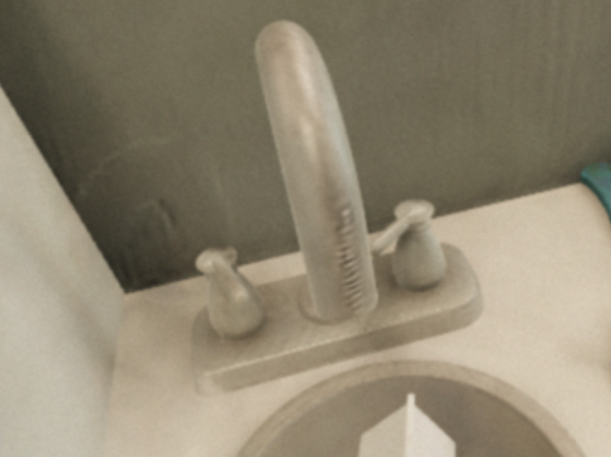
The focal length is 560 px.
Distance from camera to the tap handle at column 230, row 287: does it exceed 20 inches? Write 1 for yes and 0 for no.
0
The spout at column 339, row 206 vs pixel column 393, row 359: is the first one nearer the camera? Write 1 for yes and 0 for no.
1
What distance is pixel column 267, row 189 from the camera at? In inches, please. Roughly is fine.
13 inches
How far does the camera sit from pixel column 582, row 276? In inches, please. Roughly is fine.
11 inches
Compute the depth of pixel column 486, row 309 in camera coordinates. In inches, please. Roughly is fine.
11 inches
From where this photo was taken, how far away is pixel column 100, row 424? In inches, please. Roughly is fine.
11 inches
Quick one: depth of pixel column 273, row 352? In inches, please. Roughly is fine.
11 inches
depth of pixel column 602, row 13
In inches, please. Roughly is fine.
12 inches
